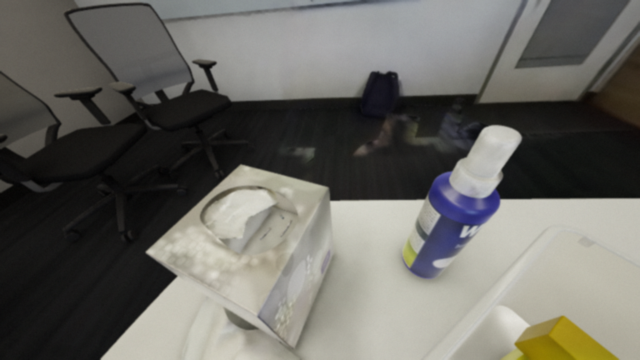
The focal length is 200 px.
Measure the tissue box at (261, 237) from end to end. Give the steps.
Physical span: about 15.9 cm
Endpoints: (200, 200), (324, 276)
Apparent span = sqrt((324 - 200)^2 + (276 - 200)^2) = 145 px
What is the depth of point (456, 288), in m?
0.24
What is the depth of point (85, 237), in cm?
125.0
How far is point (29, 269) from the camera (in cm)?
112.2
